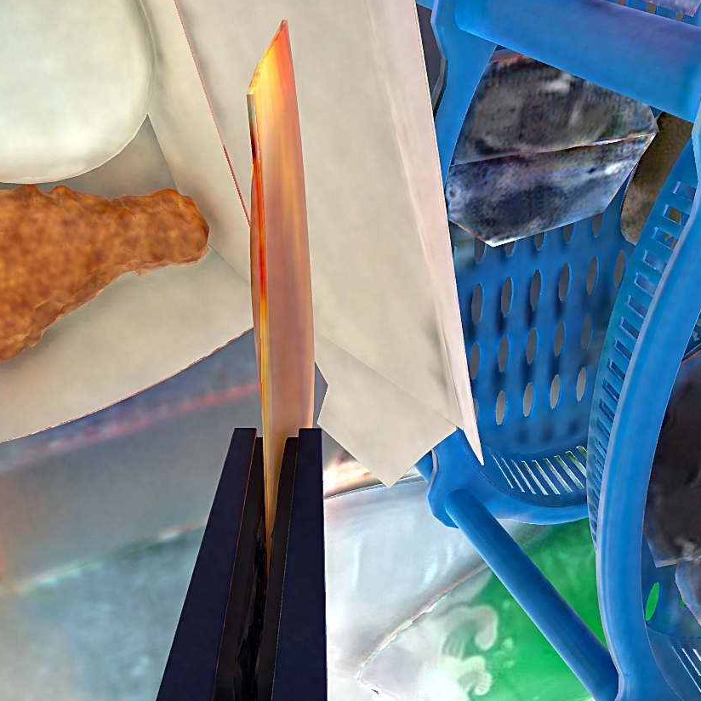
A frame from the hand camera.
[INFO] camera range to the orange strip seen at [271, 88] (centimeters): 14.4
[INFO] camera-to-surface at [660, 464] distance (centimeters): 29.9
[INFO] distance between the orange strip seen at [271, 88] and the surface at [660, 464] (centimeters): 20.3
